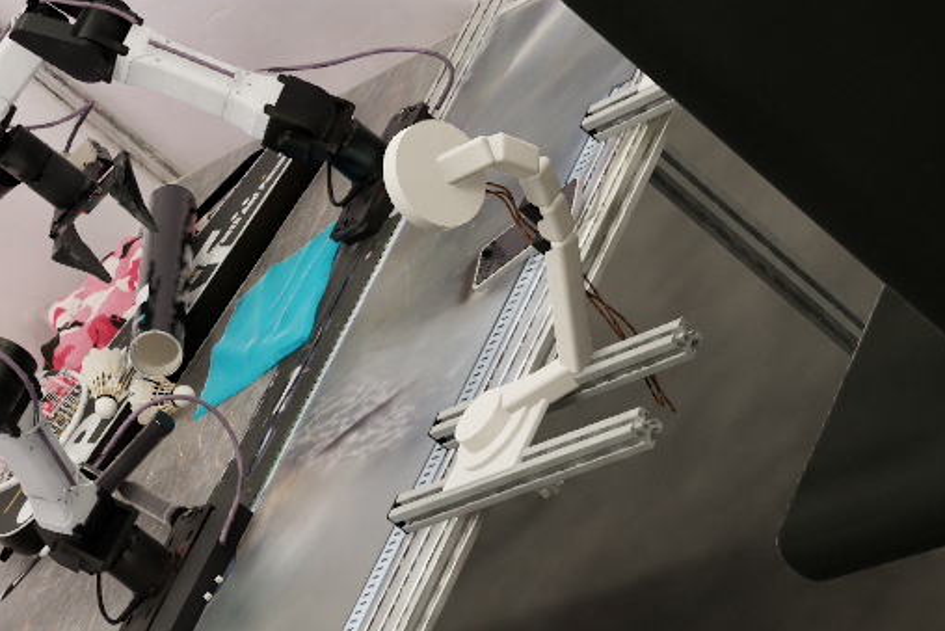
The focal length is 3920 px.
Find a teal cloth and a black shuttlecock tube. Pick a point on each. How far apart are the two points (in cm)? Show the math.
Teal cloth: at (266, 313), depth ≈ 470.8 cm
Black shuttlecock tube: at (173, 255), depth ≈ 486.8 cm
Offset in the image plane ≈ 14.0 cm
Depth offset = 486.8 - 470.8 = 16.0 cm
Total distance = sqrt(offset in the image plane^2 + depth offset^2) = sqrt(14.0^2 + 16.0^2) = 21.3 cm
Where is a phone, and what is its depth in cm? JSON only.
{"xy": [493, 259], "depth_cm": 423.6}
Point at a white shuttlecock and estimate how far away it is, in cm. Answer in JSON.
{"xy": [106, 406], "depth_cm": 478.3}
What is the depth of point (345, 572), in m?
4.033
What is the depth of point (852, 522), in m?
3.787
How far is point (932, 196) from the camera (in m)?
3.366
